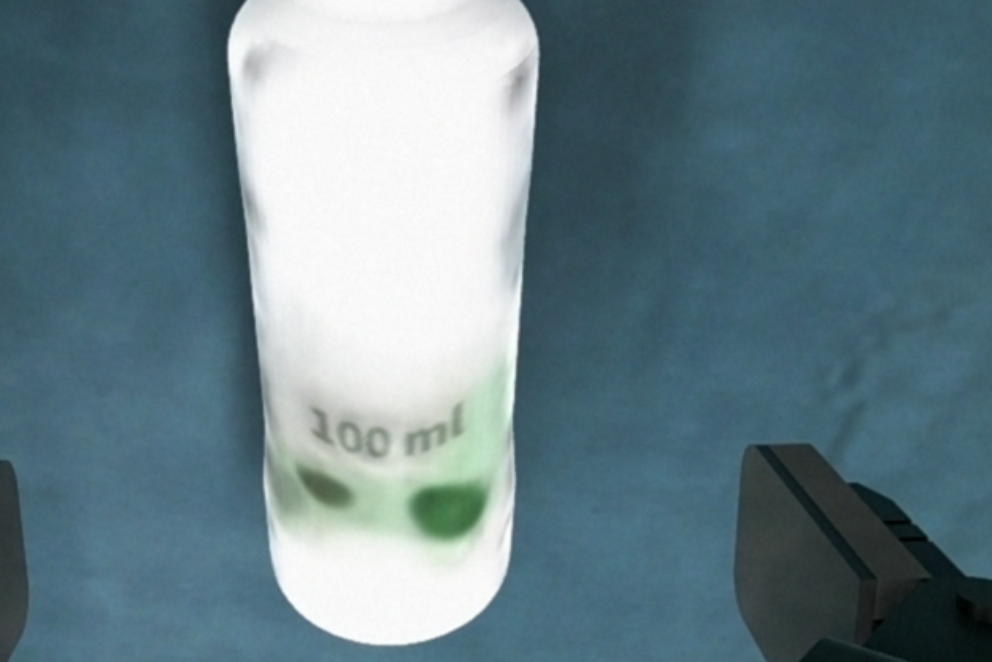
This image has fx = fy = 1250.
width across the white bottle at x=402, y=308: 3.5 centimeters
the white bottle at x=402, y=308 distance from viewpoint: 15.1 centimeters
